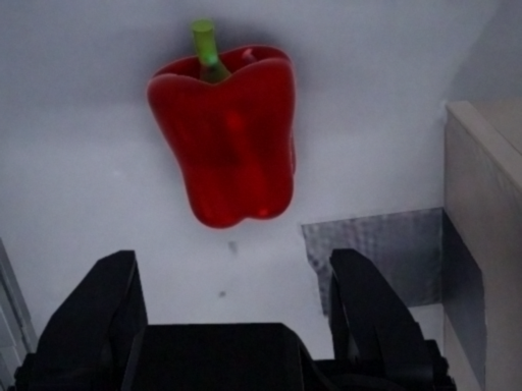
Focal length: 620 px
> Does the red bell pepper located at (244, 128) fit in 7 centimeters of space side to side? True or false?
True
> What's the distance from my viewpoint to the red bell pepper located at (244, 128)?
The camera is 7.8 inches from the red bell pepper located at (244, 128).
